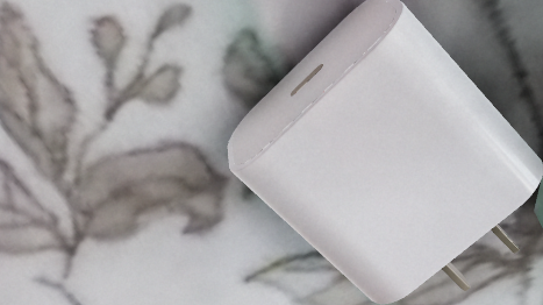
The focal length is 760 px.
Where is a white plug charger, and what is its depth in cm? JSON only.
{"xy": [383, 164], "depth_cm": 13.9}
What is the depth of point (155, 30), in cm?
15.7
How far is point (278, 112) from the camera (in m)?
0.15
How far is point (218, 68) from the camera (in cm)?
16.0
